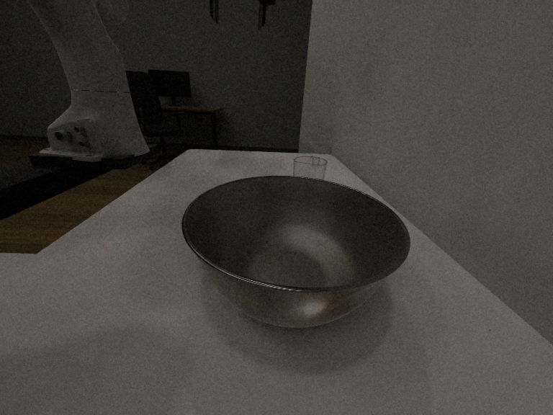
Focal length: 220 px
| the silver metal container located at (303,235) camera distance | 12.8 inches. |
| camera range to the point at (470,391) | 6.6 inches. |
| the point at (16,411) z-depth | 5.7 inches. |
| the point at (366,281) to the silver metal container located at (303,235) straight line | 7.3 inches. |
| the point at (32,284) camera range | 9.4 inches. |
